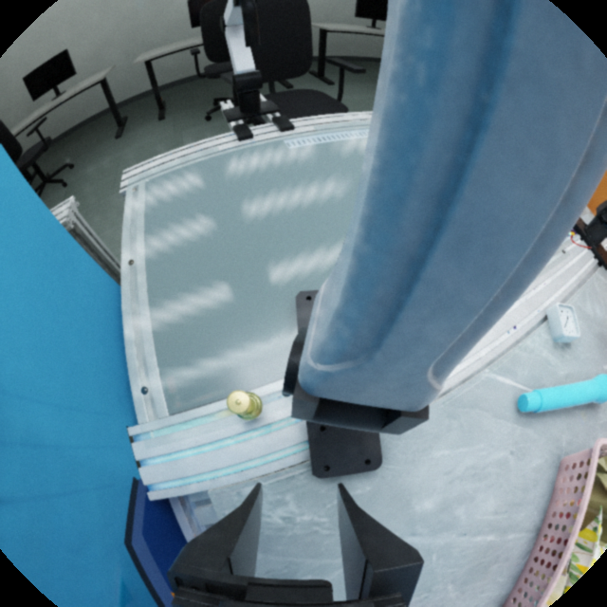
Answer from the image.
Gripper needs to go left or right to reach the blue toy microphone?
Right.

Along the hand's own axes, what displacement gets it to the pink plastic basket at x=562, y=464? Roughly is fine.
Right by 36 cm; down by 10 cm; forward by 8 cm.

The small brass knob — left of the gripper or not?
Yes.

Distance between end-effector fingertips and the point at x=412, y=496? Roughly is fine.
17 cm.

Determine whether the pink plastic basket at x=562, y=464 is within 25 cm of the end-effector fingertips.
No.

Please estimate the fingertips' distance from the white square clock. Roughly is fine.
43 cm.

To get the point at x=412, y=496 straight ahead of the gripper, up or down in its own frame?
Down.

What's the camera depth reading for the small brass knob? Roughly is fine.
21 cm.

